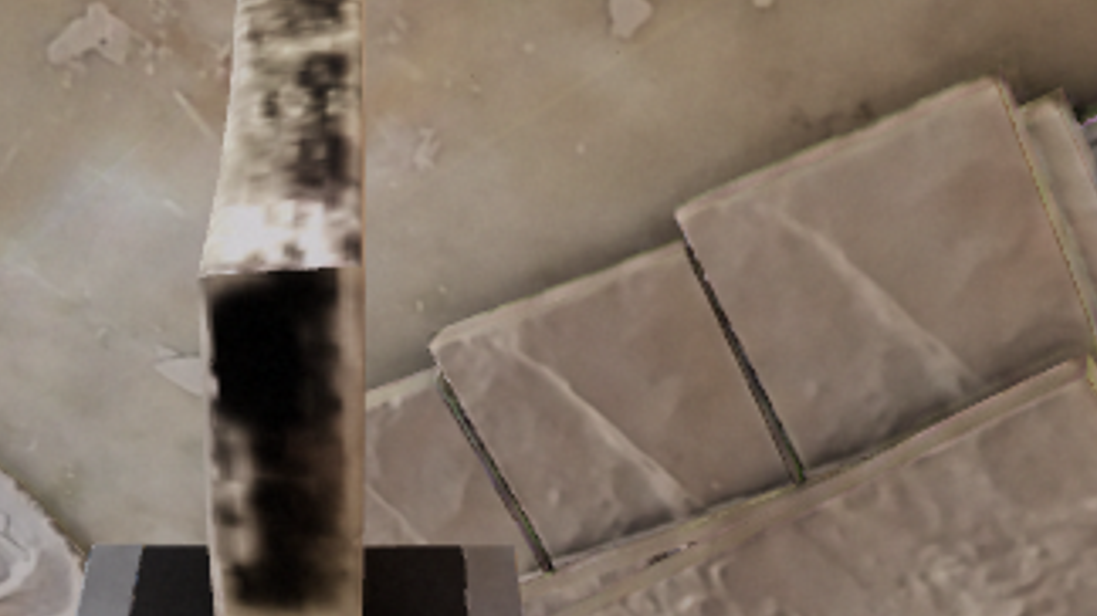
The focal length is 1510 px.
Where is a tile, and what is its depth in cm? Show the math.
Location: (956, 242)
Opposite edges: (738, 344), (1059, 215)
Span in the image = sqrt((1059 - 738)**2 + (344 - 215)**2) = 346 px
Real span ~ 10.1 cm
Distance from the camera = focal length * real span / span in the image = 1510 * 10.1 / 346 = 44.1 cm
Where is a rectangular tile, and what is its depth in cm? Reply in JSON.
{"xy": [963, 529], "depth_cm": 46.6}
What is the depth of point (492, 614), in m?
0.135
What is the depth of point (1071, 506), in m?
0.450
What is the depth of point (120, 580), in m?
0.139
